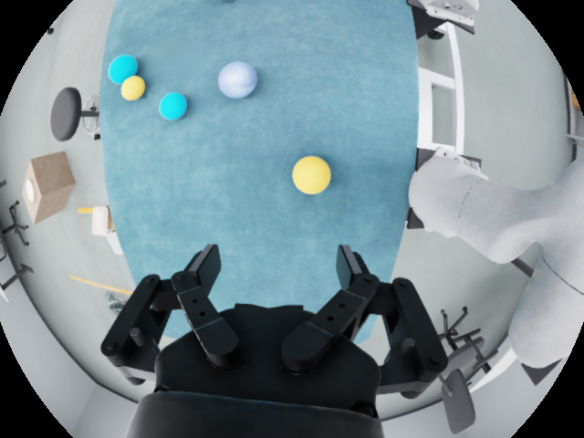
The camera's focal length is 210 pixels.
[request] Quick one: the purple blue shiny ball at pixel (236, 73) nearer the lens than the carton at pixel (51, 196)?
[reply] Yes.
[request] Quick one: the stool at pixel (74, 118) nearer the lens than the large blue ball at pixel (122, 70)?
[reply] No.
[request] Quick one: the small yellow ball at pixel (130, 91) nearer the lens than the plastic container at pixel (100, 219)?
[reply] Yes.
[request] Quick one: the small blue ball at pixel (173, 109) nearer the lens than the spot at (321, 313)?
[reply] No.
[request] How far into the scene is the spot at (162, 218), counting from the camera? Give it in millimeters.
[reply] ~396 mm.
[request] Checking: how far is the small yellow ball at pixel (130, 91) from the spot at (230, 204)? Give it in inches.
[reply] ~11.9 in.
